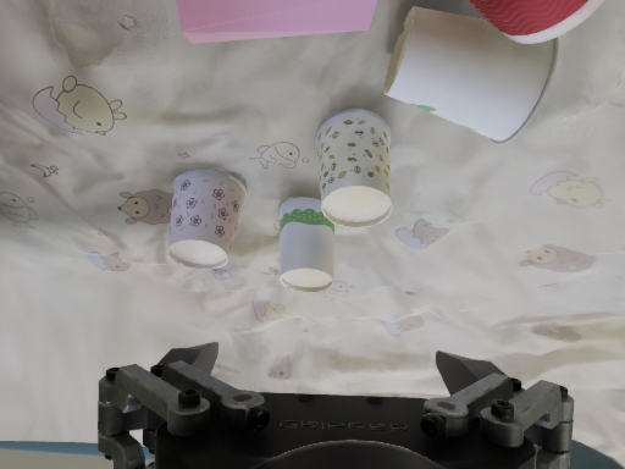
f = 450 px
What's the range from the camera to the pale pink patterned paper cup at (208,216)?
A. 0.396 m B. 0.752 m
A.
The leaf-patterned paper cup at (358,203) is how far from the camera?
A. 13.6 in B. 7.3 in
A.
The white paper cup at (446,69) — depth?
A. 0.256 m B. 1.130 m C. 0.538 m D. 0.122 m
A.
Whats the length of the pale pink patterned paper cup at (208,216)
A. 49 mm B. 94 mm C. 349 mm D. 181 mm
B.
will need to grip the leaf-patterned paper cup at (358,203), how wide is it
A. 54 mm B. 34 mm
A.
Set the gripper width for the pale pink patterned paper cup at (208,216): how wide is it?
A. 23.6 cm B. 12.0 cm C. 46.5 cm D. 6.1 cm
D.
